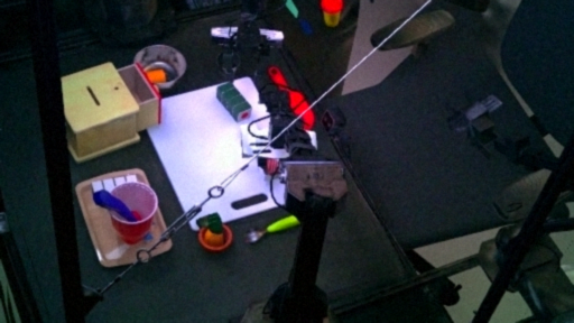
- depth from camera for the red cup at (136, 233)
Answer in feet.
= 6.2
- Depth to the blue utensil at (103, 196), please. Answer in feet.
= 6.0
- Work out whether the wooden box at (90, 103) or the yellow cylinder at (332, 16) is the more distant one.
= yellow cylinder
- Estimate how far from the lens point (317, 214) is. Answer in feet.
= 5.0
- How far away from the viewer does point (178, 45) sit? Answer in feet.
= 7.6
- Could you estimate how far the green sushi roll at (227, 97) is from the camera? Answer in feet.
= 7.1
